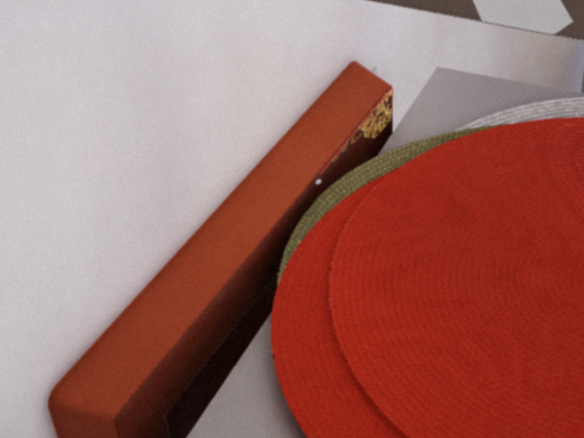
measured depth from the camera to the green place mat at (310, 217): 76.0 cm.
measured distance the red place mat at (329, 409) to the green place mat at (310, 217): 18.3 cm.
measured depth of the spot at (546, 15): 23.4 cm.
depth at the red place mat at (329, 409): 61.7 cm.
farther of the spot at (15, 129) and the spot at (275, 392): The spot at (275, 392).
